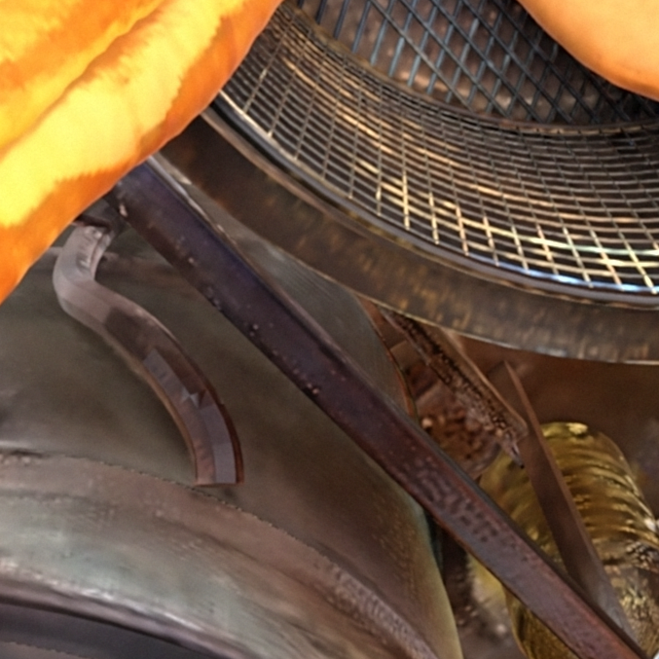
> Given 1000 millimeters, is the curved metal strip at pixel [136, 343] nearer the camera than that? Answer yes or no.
yes
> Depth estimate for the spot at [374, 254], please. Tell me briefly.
Looks like 391 millimeters.
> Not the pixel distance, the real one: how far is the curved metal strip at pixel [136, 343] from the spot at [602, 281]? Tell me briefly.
~231 millimeters
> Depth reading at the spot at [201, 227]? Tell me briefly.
Estimated at 637 millimeters.
